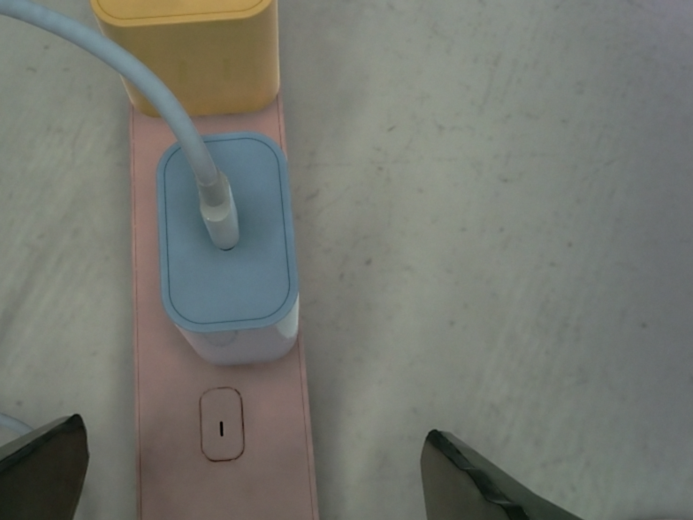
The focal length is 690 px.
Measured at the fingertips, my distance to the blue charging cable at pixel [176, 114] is 2.6 in.
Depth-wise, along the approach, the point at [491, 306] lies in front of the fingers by 2.5 in.
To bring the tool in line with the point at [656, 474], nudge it right.
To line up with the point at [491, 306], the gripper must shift right.
